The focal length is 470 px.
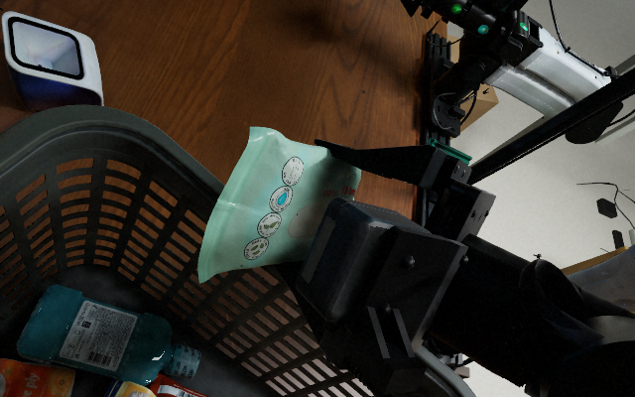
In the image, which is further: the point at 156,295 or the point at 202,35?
the point at 202,35

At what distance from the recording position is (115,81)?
67.5 cm

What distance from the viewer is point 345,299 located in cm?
17.3

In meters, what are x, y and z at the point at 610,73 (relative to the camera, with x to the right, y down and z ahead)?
(0.544, -0.231, 0.868)

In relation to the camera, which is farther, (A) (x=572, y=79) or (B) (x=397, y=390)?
(A) (x=572, y=79)

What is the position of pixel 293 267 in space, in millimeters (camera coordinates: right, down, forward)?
(-15, 41, 280)

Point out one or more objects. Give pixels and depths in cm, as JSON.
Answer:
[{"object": "grey plastic basket", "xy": [196, 192], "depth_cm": 35.9}, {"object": "barcode scanner", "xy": [36, 66], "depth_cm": 54.3}, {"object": "teal mouthwash bottle", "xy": [103, 344], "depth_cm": 47.3}]

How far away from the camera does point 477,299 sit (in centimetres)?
21.4

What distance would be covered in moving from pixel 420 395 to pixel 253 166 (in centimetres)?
28.3

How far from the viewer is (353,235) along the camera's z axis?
16.7 cm

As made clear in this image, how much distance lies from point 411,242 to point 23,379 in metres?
0.436

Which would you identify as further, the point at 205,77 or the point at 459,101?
the point at 459,101

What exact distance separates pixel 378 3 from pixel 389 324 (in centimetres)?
100.6

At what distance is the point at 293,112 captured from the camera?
802 mm

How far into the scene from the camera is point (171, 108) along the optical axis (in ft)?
2.287

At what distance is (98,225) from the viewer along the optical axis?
1.467 feet

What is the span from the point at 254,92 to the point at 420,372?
674mm

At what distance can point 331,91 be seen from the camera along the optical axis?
0.866m
